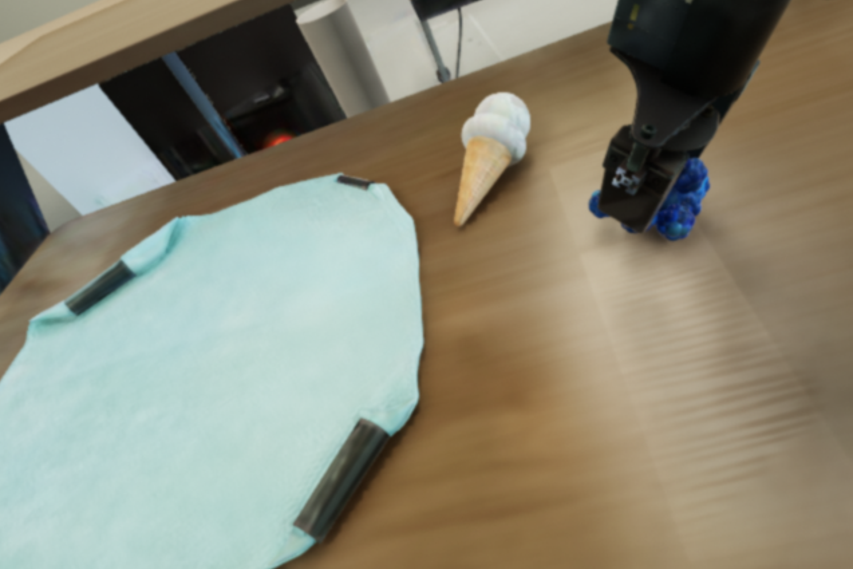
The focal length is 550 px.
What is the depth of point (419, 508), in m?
0.22
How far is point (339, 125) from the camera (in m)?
0.52
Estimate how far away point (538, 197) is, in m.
0.34
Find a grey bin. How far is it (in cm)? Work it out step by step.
Pixel: (342, 71)
Endpoints: (321, 70), (368, 46)
Size in pixels = √((368 − 321)² + (70 − 46)²) = 53 px
True size ≈ 14.3 cm
Depth = focal length × true size / size in pixels = 550 × 14.3 / 53 = 148.4 cm
